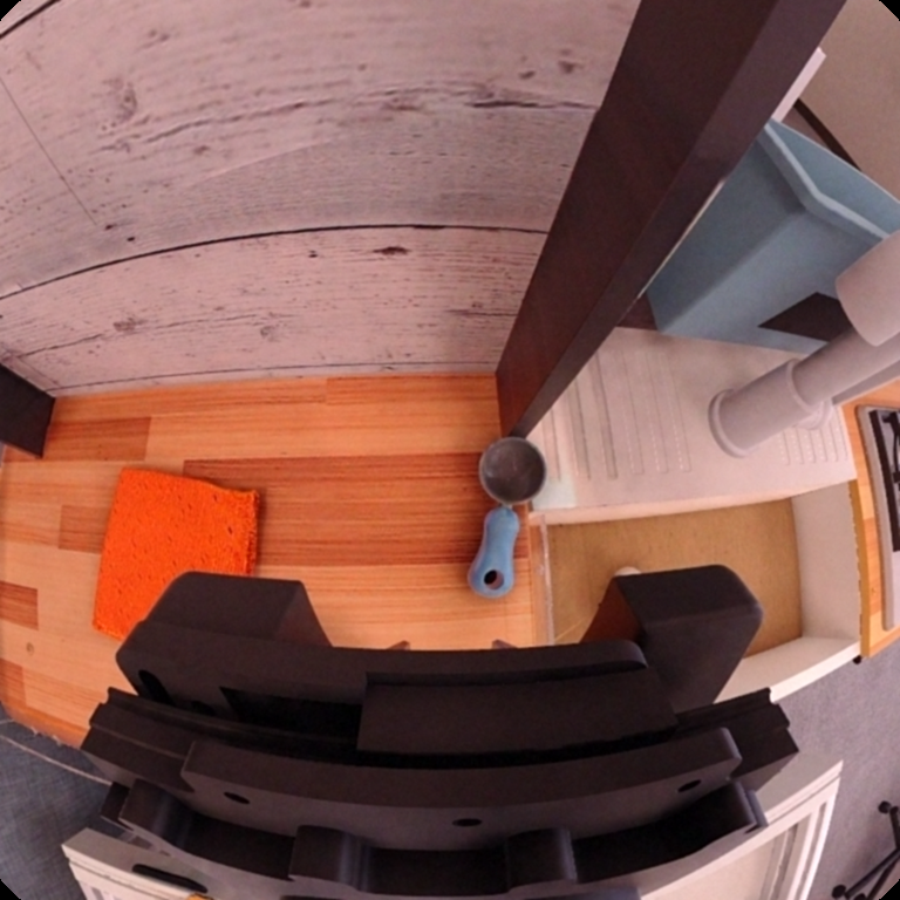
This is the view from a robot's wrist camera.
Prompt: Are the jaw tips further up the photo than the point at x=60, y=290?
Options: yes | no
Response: no

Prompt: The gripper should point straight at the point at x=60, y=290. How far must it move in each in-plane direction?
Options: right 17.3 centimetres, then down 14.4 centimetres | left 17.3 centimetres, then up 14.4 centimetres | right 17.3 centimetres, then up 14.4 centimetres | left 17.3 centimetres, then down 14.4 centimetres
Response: left 17.3 centimetres, then up 14.4 centimetres

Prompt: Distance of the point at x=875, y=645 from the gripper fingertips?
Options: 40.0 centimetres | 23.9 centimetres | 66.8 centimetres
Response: 40.0 centimetres

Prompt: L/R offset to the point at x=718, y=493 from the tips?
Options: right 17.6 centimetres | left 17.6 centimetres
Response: right 17.6 centimetres

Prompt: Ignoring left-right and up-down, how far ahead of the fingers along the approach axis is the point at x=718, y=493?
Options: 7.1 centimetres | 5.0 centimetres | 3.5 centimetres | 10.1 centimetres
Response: 10.1 centimetres

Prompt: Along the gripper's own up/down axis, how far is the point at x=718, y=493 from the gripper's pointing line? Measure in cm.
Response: Up 0.6 centimetres

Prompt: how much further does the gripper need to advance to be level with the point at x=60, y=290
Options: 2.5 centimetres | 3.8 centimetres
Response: 3.8 centimetres

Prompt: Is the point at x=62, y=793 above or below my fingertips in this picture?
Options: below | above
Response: below

